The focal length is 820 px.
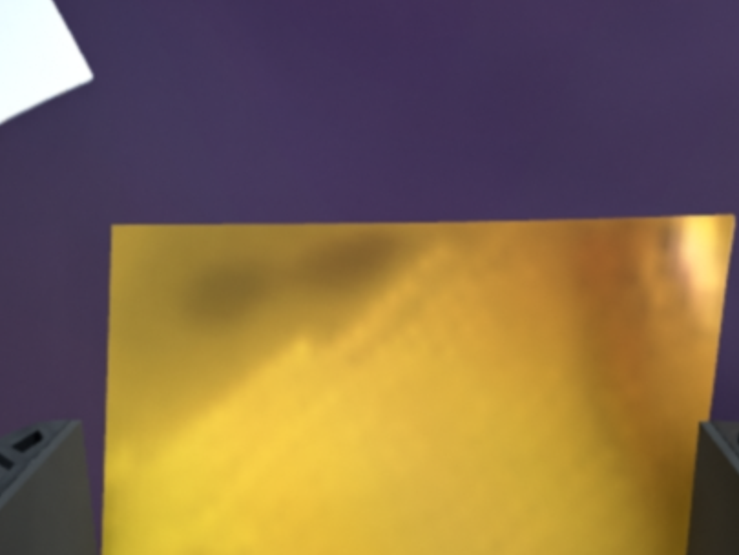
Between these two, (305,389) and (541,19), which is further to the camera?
(541,19)

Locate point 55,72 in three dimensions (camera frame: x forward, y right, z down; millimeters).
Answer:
(236, -87, -57)

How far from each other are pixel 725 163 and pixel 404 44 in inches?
3.70

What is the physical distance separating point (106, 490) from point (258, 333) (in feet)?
0.08

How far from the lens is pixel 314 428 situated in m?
0.10

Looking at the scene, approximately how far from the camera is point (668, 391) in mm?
97

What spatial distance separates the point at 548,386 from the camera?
0.321 ft

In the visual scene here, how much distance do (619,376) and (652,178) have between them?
134 millimetres

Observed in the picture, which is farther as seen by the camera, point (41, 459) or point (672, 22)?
point (672, 22)

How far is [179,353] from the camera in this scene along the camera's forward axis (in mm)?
101

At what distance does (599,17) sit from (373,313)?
16.2 cm

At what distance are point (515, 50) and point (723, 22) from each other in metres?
0.06

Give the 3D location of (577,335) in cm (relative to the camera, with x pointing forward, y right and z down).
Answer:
(9.9, 2.5, 0.7)

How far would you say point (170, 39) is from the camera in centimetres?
23.8

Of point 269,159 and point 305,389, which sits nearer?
point 305,389

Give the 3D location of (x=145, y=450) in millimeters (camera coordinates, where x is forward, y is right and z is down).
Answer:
(99, -26, 20)

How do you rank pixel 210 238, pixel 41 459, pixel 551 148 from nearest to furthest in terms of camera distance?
1. pixel 41 459
2. pixel 210 238
3. pixel 551 148

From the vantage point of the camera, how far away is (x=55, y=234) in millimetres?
226

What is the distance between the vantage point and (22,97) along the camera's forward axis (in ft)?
0.77

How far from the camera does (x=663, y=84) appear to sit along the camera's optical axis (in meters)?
0.22

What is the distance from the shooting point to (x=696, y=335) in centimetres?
9.8

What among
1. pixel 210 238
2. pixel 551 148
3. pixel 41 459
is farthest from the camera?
pixel 551 148

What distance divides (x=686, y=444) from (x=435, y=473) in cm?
3.0
